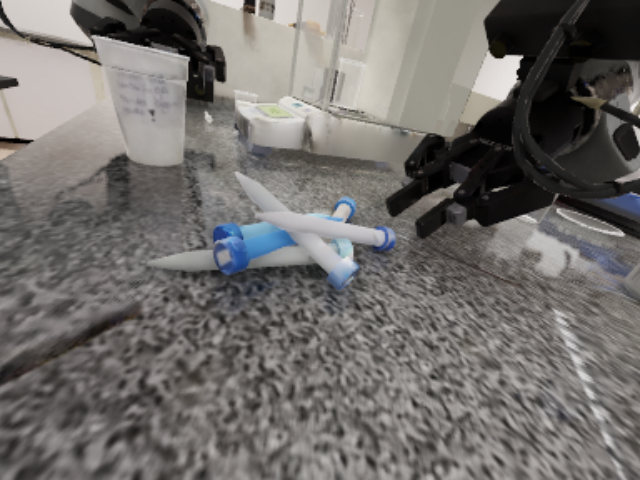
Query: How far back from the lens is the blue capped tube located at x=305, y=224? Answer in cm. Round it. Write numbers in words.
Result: Eighteen centimetres.
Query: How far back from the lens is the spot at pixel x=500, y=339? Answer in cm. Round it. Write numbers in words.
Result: Seventeen centimetres.
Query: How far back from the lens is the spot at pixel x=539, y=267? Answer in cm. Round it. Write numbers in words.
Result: Twenty-seven centimetres.
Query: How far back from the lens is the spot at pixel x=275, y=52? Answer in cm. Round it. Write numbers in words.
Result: Seventy-three centimetres.
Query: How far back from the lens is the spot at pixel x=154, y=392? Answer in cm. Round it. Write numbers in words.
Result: Eleven centimetres.
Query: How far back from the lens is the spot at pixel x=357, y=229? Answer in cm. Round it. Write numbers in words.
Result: Twenty-one centimetres.
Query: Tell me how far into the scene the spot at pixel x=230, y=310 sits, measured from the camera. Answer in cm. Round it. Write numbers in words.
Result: Fifteen centimetres.
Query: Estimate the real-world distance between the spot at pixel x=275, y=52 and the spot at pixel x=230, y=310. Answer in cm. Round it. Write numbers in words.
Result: Eighty centimetres.
